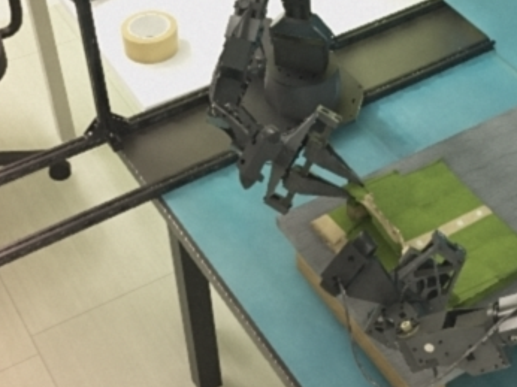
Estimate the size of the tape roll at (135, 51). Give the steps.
Actual size ≈ 10.4 cm
Edge pixels: (121, 37), (178, 37)
Size in pixels = 178 − 121 = 57 px
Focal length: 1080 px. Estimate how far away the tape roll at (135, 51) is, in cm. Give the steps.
Distance = focal length × actual size ÷ size in pixels = 1080 × 10.4 ÷ 57 = 197.1 cm
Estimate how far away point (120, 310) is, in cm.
247.8
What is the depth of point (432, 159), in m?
1.681
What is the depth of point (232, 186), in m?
1.768
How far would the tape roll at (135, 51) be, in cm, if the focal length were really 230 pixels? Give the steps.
Distance = focal length × actual size ÷ size in pixels = 230 × 10.4 ÷ 57 = 42.0 cm
